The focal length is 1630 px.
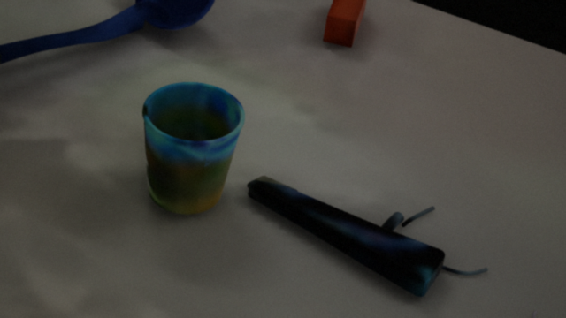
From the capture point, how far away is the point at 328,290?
1149 millimetres

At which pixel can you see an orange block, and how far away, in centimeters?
[338,22], 138.0 centimeters

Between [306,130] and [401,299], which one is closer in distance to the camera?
[401,299]

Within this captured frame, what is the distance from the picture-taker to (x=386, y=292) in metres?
1.154

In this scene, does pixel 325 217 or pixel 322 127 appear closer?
pixel 325 217

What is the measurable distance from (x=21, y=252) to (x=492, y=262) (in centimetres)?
34.0

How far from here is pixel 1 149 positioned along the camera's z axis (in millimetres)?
1228

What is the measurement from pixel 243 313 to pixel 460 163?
0.255 m

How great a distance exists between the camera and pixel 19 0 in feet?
4.561

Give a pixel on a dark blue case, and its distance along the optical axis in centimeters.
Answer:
[361,243], 116.6 centimeters

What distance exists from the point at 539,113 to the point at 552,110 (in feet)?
0.041

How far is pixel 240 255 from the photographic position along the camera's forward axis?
1166mm

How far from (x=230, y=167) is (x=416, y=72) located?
8.52 inches

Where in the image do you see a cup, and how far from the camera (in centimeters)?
(202, 155), 115.0 centimeters

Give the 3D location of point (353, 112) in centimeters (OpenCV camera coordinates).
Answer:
(5.7, -3.8, 132.1)

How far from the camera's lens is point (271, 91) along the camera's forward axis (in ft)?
4.364

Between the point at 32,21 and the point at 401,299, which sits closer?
the point at 401,299

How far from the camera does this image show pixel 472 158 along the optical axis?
129.1 centimetres

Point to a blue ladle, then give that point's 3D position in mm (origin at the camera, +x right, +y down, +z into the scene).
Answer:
(189, 10), at (-79, -126, 1375)

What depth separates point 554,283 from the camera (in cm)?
118.4

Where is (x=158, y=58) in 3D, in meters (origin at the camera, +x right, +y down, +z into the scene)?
(-0.103, -0.083, 1.347)
